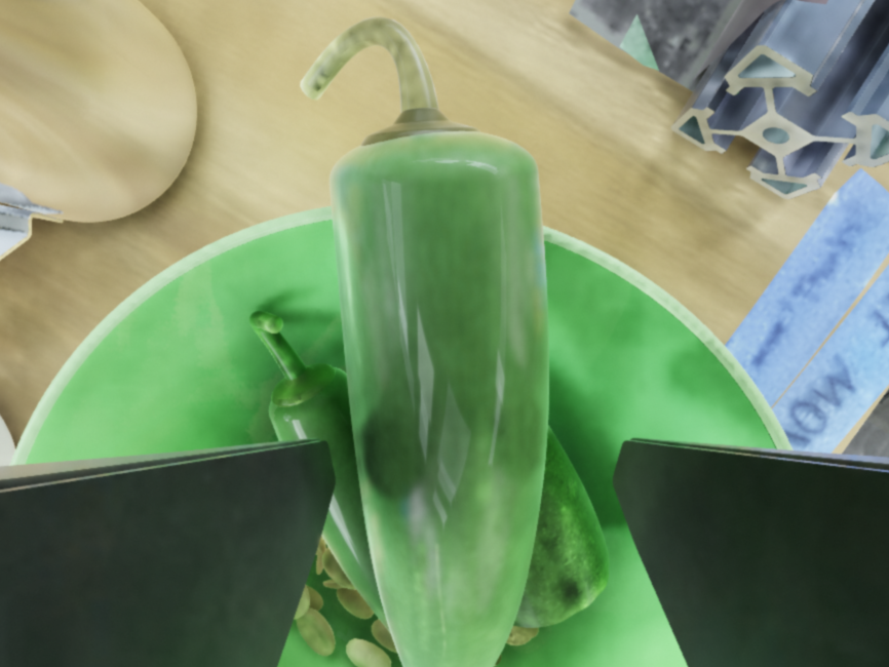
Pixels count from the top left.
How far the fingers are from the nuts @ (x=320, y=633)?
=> Around 9.2 cm
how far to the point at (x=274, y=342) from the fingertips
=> Around 5.6 cm
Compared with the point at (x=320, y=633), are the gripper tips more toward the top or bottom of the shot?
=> Top
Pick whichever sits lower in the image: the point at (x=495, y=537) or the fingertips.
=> The point at (x=495, y=537)
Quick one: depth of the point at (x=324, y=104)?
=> Around 14.6 cm
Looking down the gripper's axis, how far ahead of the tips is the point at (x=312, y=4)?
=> Around 12.2 cm
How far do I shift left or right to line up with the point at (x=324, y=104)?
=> Left 4.6 cm
